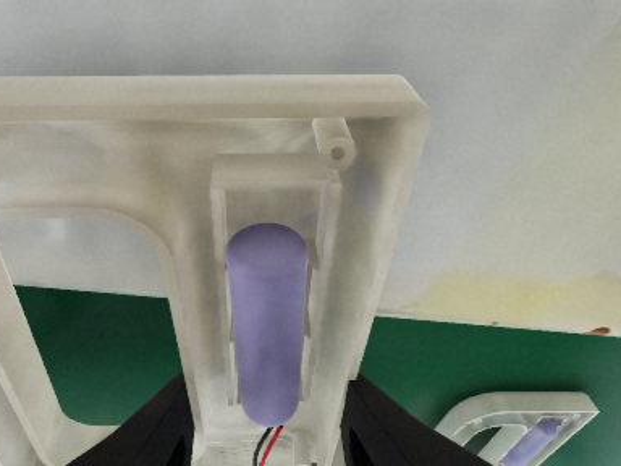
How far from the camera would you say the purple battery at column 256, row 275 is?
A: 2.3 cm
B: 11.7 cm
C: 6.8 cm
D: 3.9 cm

C

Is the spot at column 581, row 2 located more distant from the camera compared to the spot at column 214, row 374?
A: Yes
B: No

B

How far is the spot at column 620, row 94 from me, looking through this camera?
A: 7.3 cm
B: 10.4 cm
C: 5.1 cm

B

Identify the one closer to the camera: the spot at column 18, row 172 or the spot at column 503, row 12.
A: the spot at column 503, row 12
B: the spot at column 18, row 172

B

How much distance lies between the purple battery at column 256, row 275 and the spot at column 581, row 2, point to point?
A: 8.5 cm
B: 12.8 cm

A

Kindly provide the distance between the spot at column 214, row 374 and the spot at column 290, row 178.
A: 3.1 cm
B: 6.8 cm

B

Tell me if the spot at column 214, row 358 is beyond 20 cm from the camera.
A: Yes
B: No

B

